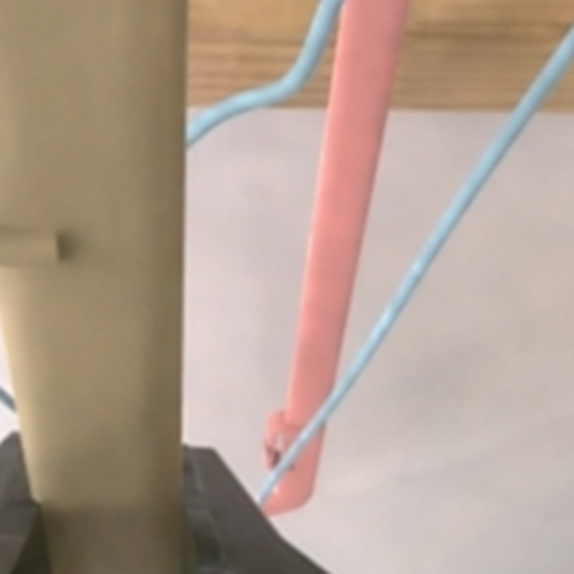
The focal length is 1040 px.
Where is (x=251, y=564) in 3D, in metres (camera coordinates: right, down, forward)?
(-0.003, 0.026, 0.099)

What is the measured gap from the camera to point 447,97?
0.37 m

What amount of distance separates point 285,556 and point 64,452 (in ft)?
0.08

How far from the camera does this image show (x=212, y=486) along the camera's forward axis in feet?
0.41

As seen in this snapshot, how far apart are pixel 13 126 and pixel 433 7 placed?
0.934ft

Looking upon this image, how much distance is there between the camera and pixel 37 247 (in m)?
0.08

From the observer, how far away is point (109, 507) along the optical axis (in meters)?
0.11

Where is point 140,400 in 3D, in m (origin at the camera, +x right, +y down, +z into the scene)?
(-0.014, 0.011, 0.099)

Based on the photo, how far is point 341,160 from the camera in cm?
31.4

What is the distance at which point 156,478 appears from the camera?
11.0 centimetres

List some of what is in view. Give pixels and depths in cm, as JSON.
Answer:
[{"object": "thick pink hanger", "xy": [359, 150], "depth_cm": 31.1}]

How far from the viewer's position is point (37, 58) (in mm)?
69

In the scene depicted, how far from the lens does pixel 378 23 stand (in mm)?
277

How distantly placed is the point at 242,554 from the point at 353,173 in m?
0.23
